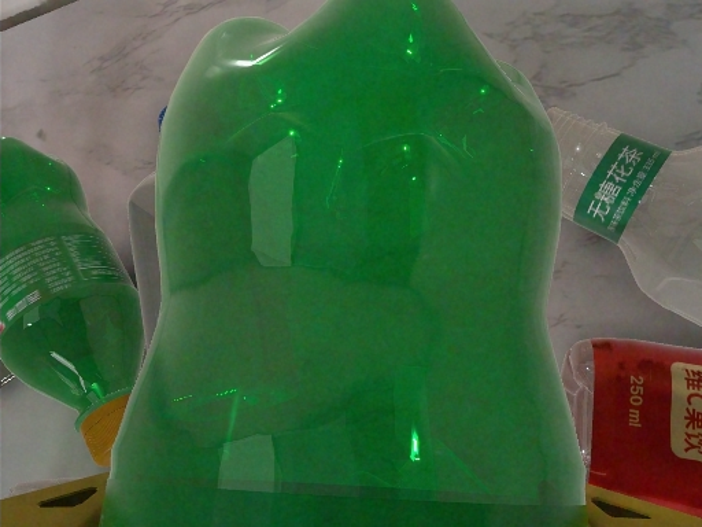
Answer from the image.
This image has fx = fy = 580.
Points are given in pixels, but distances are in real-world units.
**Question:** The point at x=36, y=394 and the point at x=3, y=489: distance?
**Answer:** Roughly 45 mm

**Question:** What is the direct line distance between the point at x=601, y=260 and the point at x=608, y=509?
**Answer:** Roughly 187 mm

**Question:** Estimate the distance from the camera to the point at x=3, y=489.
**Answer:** Roughly 278 mm

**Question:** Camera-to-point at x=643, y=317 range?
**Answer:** Roughly 236 mm

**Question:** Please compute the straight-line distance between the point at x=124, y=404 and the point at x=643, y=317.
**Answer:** Roughly 213 mm

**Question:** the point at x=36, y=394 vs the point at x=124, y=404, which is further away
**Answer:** The point at x=36, y=394

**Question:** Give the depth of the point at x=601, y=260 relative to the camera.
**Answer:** Roughly 246 mm

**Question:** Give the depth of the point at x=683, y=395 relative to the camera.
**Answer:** Roughly 180 mm

